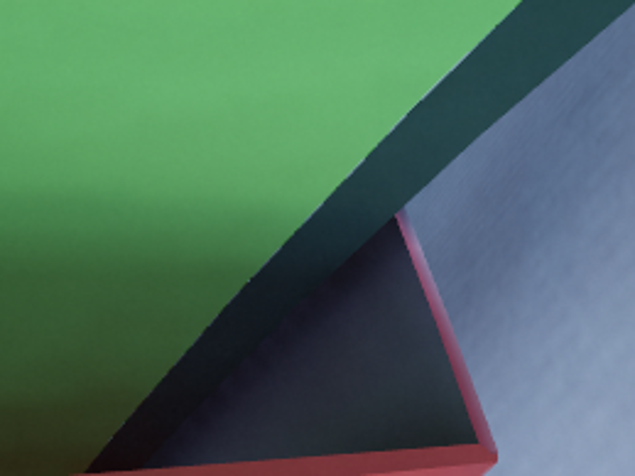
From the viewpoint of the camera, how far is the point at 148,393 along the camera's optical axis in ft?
0.479

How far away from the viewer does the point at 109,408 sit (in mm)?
146

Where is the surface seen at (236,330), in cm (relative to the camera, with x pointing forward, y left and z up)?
(13.3, 1.1, -1.4)

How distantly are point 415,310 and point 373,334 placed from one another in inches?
0.40

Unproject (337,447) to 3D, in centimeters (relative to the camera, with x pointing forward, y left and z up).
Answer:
(13.0, -0.4, -3.1)

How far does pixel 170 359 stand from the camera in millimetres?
136

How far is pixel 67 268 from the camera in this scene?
10.3cm

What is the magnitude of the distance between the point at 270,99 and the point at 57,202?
0.077 ft

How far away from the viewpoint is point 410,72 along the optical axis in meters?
0.085

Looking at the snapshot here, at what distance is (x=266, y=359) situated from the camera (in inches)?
5.98

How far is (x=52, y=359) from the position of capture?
123mm

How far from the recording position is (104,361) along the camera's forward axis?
12.9 cm

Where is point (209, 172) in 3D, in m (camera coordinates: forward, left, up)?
(0.093, 0.010, 0.007)

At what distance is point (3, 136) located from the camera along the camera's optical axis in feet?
0.259

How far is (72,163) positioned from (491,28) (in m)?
0.041
